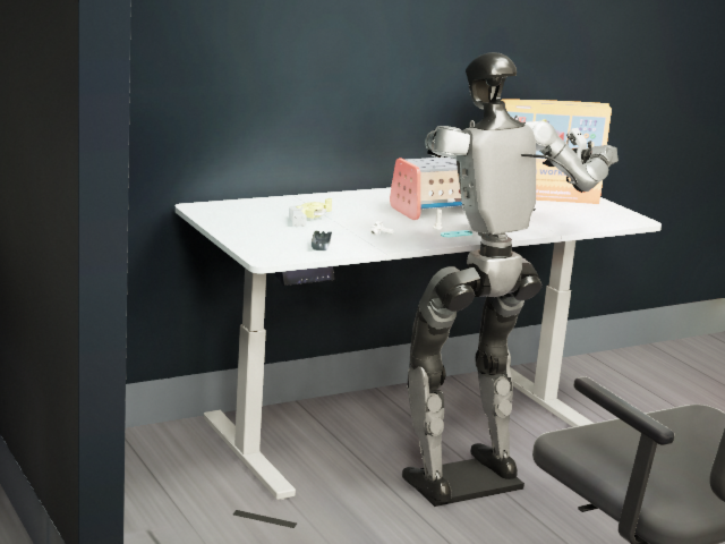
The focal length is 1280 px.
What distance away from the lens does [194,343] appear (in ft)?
13.27

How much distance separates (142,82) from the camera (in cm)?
368.1

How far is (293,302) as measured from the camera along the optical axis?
417.6 centimetres

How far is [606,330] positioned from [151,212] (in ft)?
6.38

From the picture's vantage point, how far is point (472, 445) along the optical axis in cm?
399.0

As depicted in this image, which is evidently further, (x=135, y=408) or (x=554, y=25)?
(x=554, y=25)

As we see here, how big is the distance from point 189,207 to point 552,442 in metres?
1.38

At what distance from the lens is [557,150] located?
3.54m

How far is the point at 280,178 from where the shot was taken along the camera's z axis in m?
4.00

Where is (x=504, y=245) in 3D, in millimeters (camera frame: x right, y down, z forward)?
(390, -73, 3508)

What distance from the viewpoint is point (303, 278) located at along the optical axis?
11.197 ft

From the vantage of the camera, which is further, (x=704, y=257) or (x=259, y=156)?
(x=704, y=257)

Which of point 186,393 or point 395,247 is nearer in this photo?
point 395,247

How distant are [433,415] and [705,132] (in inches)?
72.08

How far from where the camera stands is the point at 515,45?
4271mm

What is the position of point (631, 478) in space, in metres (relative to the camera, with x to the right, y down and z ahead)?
(0.574, 0.441, 2.726)

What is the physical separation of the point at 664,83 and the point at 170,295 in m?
1.98
